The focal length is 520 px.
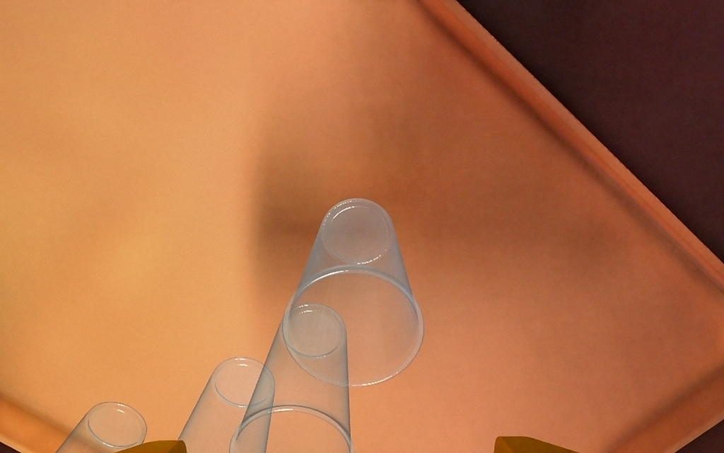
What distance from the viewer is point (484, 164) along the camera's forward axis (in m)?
0.158

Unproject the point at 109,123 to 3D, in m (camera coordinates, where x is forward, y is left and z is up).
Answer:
(0.154, 0.075, 0.031)

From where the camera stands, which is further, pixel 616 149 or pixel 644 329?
pixel 644 329

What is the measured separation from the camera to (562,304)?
177mm

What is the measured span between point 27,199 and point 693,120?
0.206 meters

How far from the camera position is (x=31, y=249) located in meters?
0.171

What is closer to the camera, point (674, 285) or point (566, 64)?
point (566, 64)

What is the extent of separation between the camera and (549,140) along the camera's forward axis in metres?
0.155

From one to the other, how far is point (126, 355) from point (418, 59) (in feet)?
0.471

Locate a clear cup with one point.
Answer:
(346, 332)

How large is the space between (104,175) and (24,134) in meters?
0.025

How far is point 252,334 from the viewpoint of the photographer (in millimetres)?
183

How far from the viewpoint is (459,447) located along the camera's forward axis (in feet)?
0.666

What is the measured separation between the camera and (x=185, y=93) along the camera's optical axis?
0.493 feet

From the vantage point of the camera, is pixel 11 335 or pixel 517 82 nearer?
pixel 517 82

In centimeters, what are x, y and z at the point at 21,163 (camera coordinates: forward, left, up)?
(15.9, 10.4, 1.9)

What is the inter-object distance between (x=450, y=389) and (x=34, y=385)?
0.506 ft

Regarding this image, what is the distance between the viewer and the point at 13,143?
15.7 cm
